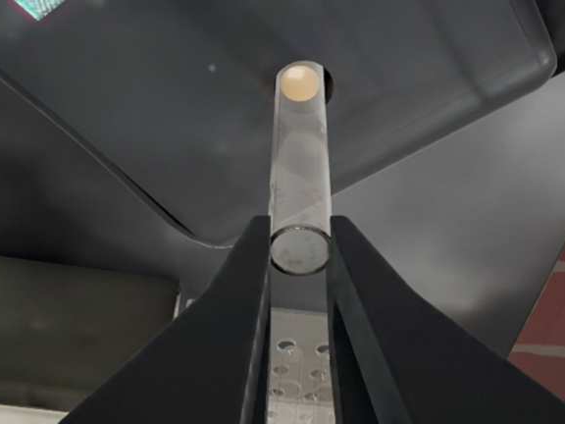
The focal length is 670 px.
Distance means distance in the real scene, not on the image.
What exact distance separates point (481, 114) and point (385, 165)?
0.029 m

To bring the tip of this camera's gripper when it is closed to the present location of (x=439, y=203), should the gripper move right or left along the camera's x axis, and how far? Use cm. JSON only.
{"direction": "right", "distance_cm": 6.2}

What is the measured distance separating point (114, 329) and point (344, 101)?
0.161 metres

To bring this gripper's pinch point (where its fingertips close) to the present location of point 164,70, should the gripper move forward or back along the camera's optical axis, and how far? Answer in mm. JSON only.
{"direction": "forward", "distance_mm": 37}

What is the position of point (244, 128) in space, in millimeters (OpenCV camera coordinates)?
(-10, -21, 171)

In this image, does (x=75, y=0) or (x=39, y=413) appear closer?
(x=75, y=0)

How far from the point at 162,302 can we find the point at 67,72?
15.7 cm

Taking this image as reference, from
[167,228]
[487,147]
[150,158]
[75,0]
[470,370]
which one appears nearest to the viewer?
[470,370]

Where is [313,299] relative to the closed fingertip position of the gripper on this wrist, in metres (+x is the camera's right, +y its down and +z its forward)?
(0.012, 0.036, 0.196)

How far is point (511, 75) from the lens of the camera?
6.54 inches

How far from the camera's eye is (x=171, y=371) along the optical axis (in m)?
0.066

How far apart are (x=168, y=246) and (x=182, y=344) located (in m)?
0.229

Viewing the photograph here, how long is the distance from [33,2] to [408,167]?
165 mm

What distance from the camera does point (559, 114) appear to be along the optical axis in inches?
9.98

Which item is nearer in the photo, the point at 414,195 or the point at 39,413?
the point at 39,413

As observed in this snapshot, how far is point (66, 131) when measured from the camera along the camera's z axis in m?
0.170

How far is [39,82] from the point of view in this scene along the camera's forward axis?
0.158 m

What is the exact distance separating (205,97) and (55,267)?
0.550 ft

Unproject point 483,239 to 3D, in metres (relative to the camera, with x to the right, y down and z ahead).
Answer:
(0.087, 0.012, 0.293)

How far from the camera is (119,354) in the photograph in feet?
0.886

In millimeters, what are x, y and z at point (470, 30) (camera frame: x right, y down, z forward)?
(43, -42, 155)

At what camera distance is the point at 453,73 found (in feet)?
0.534

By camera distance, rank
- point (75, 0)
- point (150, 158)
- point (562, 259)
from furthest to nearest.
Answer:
point (562, 259)
point (150, 158)
point (75, 0)

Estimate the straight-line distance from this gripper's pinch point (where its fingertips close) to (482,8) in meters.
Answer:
0.073

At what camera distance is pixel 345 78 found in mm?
161

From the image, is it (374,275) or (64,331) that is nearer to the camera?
(374,275)

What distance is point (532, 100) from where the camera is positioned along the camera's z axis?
0.819 ft
